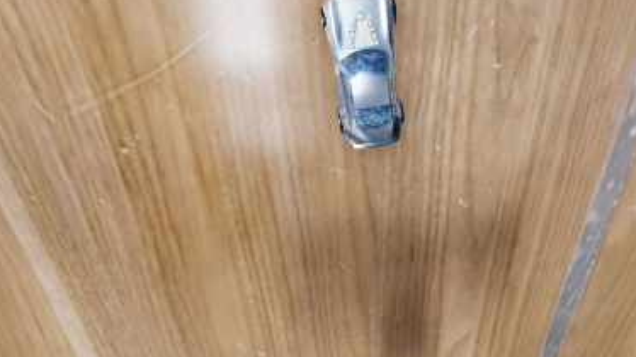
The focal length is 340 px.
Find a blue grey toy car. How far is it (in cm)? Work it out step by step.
Position in the image: (356, 68)
Edges: (333, 70), (394, 60)
Apparent size = sqrt((394 - 333)**2 + (70 - 60)**2) = 62 px
Actual size ~ 2.9 cm
Distance = focal length * actual size / apparent size = 340 * 2.9 / 62 = 15.9 cm
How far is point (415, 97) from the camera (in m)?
0.181
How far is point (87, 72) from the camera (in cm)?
15.3
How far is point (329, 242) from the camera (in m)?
0.213
